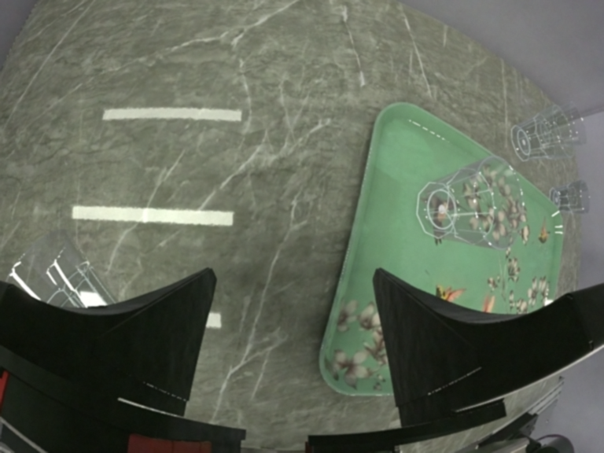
1. Is the spot at pixel x=377, y=8 further back in the scene than the spot at pixel x=180, y=200?
Options: Yes | No
Yes
2. Distance of the spot at pixel x=264, y=257 from the lens?
Options: 23.8 cm | 42.2 cm
23.8 cm
3. Checking: how far is the clear glass at x=495, y=196 from my camera right now?
Options: 12.5 cm | 3.6 cm | 23.3 cm | 6.7 cm
23.3 cm
4. Which is closest to the camera between the spot at pixel x=403, y=293 and the spot at pixel x=362, y=126?
Options: the spot at pixel x=362, y=126 | the spot at pixel x=403, y=293
the spot at pixel x=403, y=293
5. What's the camera depth reading for the spot at pixel x=538, y=172?
Options: 19.6 cm | 35.8 cm | 65.5 cm
35.8 cm
6. please estimate depth for the spot at pixel x=189, y=84
Options: 12.7 cm | 22.5 cm
22.5 cm
